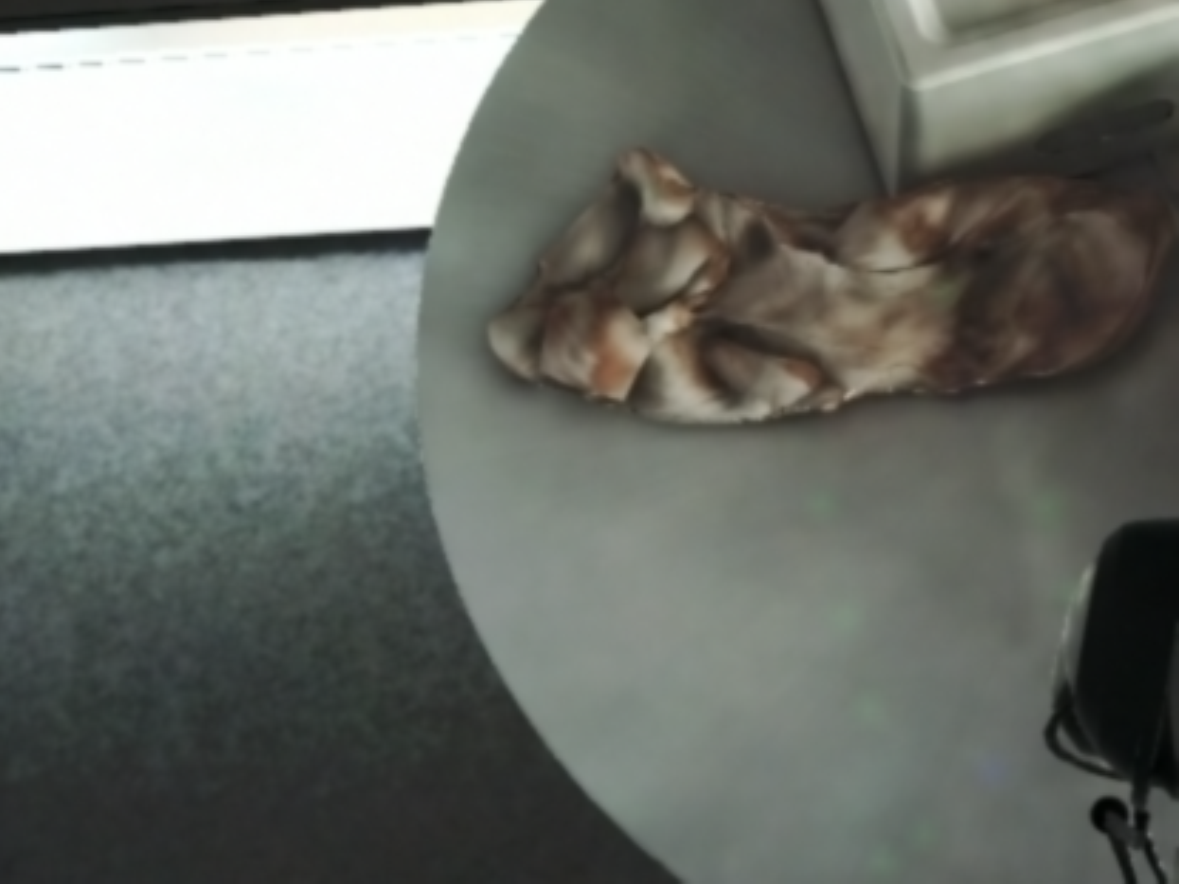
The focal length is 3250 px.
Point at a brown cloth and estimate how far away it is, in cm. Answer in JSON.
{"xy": [862, 291], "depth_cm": 219.6}
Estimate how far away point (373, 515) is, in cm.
305.0
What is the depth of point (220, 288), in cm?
318.6
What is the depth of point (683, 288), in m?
2.228
